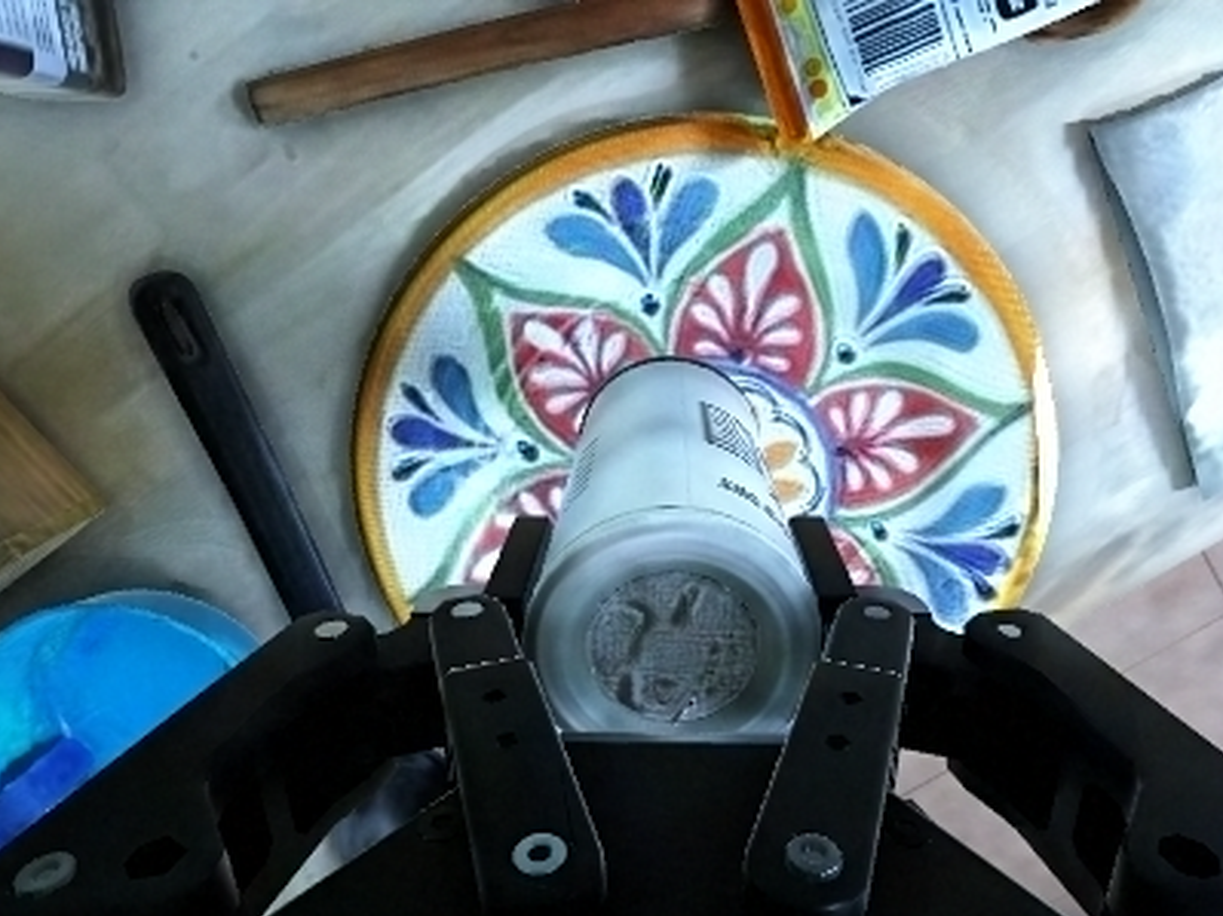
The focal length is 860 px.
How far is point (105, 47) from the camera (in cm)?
27.7
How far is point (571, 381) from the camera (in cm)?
32.2
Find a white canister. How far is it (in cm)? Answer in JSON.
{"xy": [666, 442], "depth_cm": 16.8}
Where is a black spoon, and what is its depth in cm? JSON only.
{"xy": [206, 396], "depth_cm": 31.7}
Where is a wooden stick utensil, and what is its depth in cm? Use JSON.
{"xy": [372, 78], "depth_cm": 28.2}
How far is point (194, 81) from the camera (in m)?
0.292
